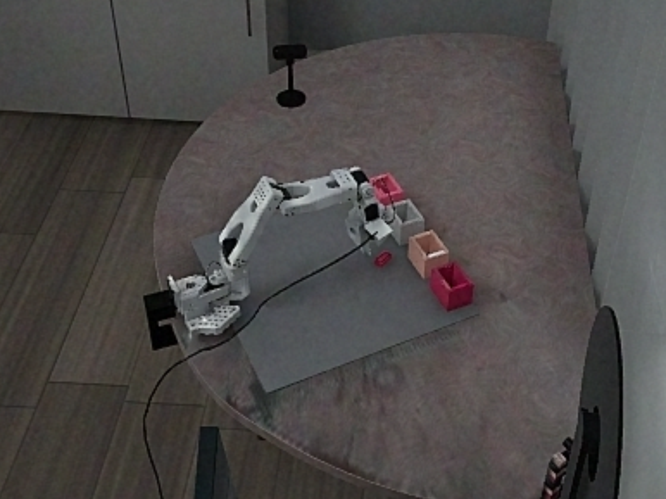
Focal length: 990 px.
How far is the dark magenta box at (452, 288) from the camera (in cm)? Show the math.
Actual span ~ 7.7 cm
Opposite edges: (444, 264), (459, 307)
Apparent span = sqrt((459 - 444)**2 + (307 - 264)**2) = 46 px
Distance = focal length * actual span / apparent span = 990 * 7.7 / 46 = 165.7 cm
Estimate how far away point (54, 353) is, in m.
2.53
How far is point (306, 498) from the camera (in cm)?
224.1
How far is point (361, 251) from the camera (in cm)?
179.8
